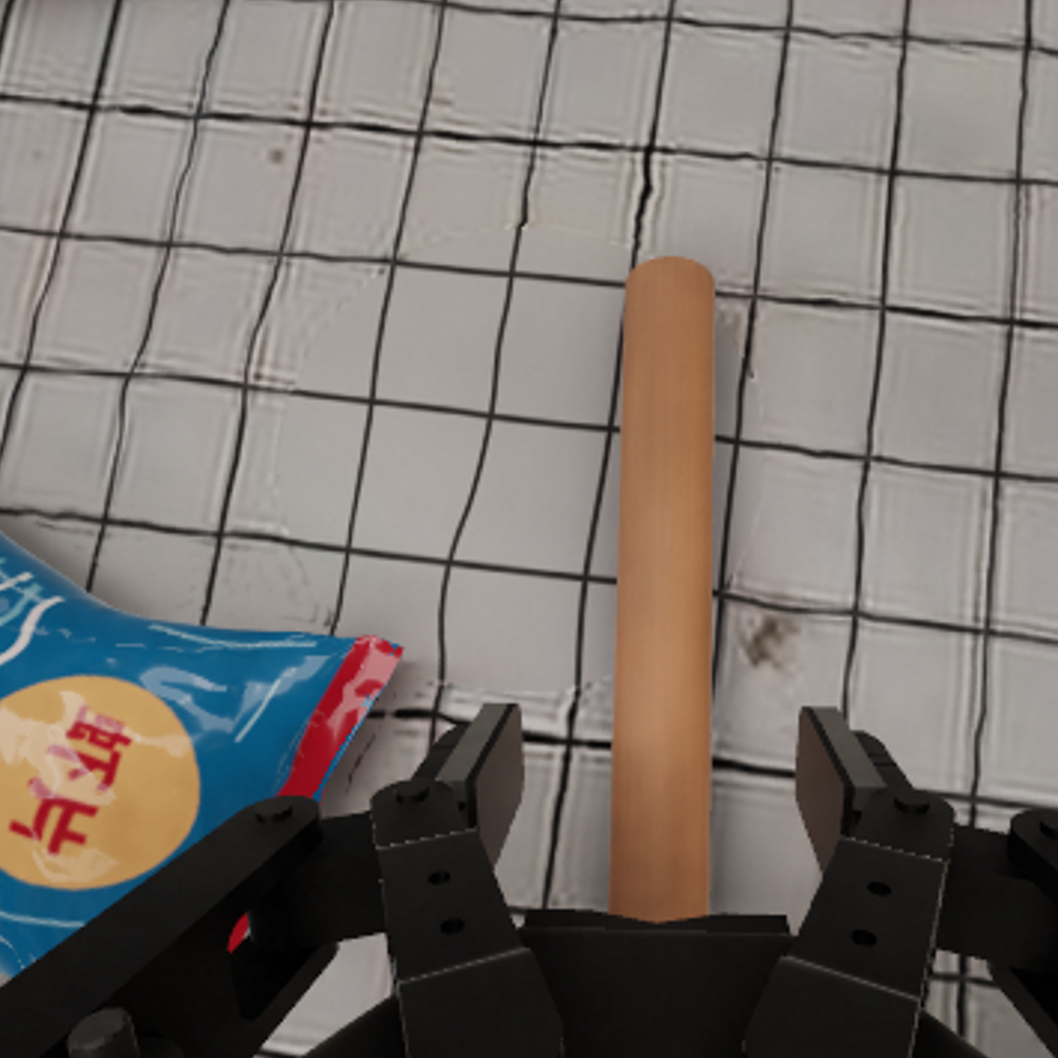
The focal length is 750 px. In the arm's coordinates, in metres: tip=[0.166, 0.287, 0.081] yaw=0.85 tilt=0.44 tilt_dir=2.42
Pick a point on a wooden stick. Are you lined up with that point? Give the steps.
Wooden stick: at (648, 788)
Going straight down, the gripper lands at: (658, 750)
Gap right in the image ≈ -0.003 m
Gap up in the image ≈ -0.009 m
Image right, in the arm's axes = (cos(yaw), sin(yaw)) = (cos(0.85), sin(0.85)) = (0.660, 0.751)
Image up, in the arm's axes = (-sin(yaw), cos(yaw)) = (-0.751, 0.660)
Move = gap right × image right + gap up × image up = -0.003 × (0.660, 0.751) + (-0.009) × (-0.751, 0.660) = (0.005, -0.008) m
Target = tip + move = (0.166, 0.287) + (0.005, -0.008) = (0.171, 0.279) m
Distance to move = √(0.005² + (-0.008)²) = 0.009 m
Lined up (within 0.02 m)? 0.009 < 0.02, so yes
